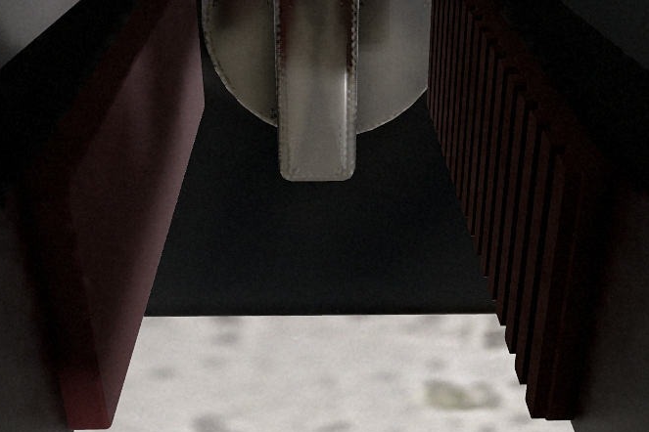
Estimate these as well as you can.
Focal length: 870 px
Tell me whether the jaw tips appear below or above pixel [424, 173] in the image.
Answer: above
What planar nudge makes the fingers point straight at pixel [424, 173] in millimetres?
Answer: right: 23mm, then down: 44mm
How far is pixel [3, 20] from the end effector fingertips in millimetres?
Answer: 77mm
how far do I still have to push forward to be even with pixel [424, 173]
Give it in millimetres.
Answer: 48mm
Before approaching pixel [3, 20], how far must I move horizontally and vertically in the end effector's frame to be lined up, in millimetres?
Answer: left: 59mm, then down: 11mm
